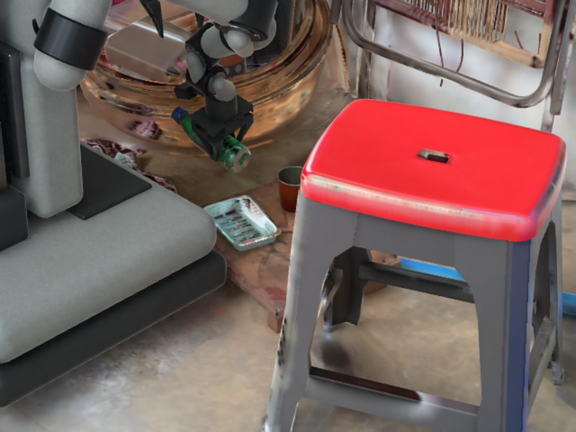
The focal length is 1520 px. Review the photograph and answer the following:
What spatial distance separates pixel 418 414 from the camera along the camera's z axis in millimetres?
2193

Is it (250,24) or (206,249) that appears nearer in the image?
(250,24)

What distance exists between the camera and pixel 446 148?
2160mm

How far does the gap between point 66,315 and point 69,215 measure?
225 millimetres

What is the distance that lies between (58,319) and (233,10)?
53.8 cm

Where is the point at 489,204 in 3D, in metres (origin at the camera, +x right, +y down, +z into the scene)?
(0.269, -0.015, 2.028)

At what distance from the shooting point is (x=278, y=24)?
3.08 metres

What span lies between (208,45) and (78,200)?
1.110ft

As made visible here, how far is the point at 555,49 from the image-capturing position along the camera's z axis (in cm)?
270.5

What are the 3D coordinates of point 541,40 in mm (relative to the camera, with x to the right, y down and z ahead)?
(460, -318, 2754)

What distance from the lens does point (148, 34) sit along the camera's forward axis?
2.99m

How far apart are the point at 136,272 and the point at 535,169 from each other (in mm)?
668

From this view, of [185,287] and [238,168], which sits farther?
[238,168]

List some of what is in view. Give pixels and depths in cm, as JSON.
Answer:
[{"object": "woven folding chair", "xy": [562, 41], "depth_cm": 269.0}, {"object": "light green soap dish", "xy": [240, 207], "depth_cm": 273.5}]

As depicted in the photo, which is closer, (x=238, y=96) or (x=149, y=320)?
(x=149, y=320)

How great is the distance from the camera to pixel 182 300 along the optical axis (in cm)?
249.3

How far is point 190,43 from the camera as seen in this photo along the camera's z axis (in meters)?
2.58

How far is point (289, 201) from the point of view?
2718 millimetres
